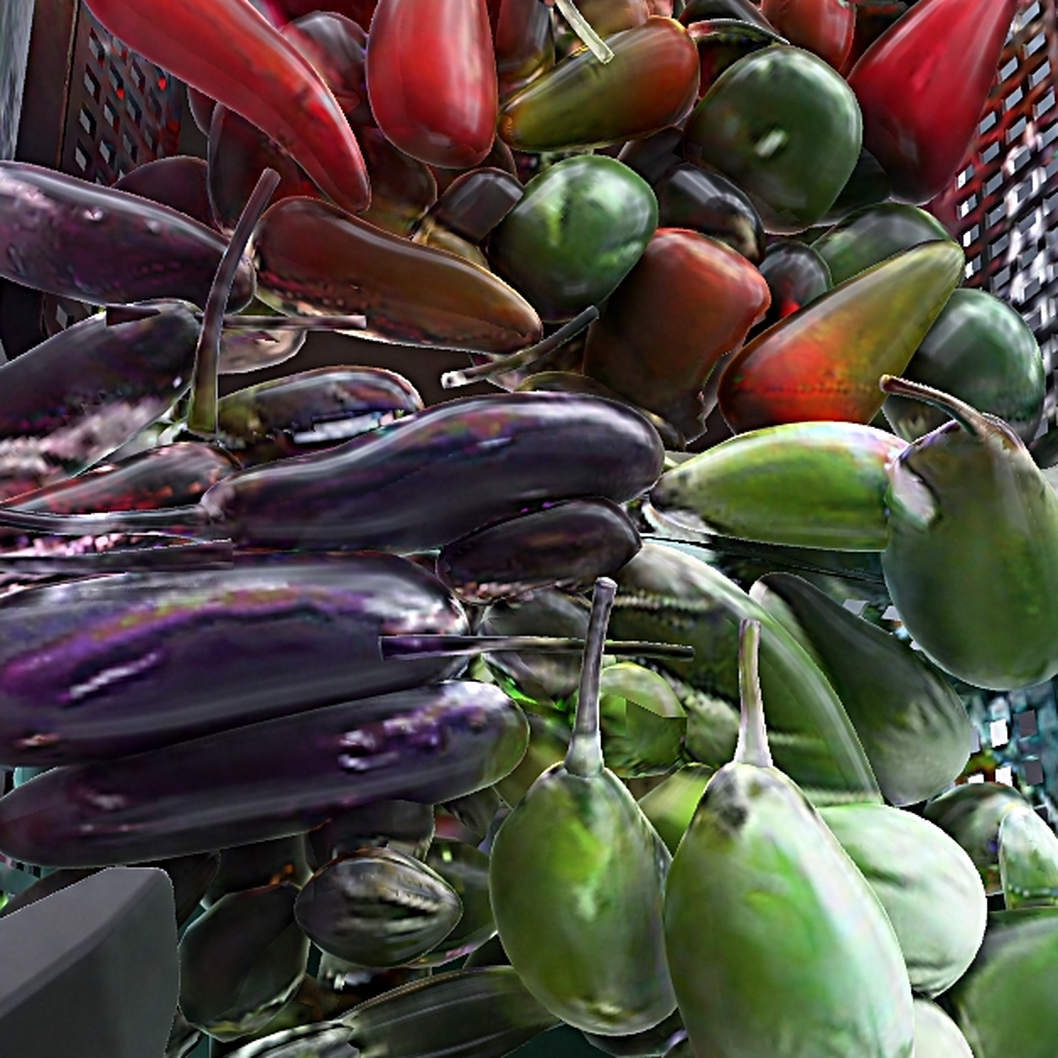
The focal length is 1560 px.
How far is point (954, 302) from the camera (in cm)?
51.6
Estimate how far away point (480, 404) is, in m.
0.407
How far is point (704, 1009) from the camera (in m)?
0.350
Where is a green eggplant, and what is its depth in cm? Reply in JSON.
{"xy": [802, 908], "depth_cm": 35.1}
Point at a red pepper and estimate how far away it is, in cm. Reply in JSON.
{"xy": [407, 48], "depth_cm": 46.1}
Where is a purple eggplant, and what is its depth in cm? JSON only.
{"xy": [323, 493], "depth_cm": 38.6}
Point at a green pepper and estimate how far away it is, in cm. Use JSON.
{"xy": [559, 232], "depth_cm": 47.6}
